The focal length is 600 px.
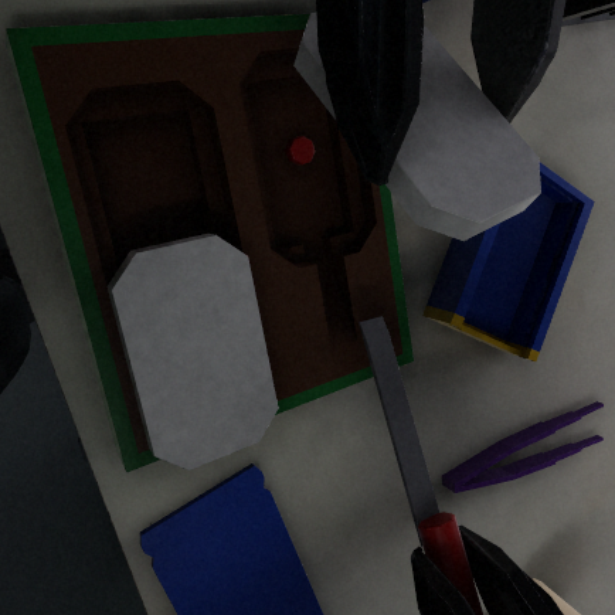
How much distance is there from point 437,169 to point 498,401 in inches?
8.93

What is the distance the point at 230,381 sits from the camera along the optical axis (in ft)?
0.805

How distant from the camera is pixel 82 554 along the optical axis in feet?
3.615

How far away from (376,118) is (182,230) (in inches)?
5.02

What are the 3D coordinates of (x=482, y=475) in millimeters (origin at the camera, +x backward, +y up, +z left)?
(-358, -100, -105)

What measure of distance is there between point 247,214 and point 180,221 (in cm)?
2.9

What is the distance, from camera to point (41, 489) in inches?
41.42

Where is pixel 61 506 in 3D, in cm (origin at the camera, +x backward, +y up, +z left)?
(-107.1, -33.3, 41.1)

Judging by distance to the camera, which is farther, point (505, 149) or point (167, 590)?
point (167, 590)

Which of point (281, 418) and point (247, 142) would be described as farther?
point (281, 418)

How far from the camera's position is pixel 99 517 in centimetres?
110.3

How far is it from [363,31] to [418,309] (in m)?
0.204

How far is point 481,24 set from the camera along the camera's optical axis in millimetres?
188

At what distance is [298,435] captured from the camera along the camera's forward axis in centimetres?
30.4

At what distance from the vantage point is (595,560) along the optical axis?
0.434m

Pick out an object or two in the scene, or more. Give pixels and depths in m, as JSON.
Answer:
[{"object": "card", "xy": [221, 573], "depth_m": 0.293}, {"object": "spatula", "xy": [427, 517], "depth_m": 0.250}, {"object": "tweezers", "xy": [475, 475], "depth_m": 0.346}]

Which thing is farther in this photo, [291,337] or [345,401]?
[345,401]

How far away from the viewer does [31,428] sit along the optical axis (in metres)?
1.028
